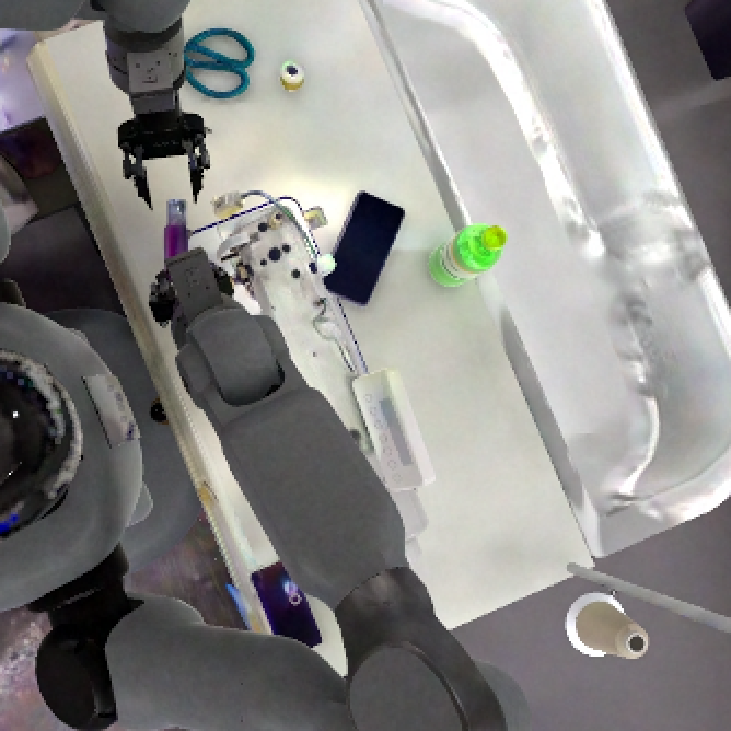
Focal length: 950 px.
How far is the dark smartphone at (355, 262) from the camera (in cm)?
146.4
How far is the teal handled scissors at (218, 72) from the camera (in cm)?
147.9
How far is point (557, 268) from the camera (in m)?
1.705
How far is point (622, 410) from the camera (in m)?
1.698
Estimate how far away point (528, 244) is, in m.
1.704
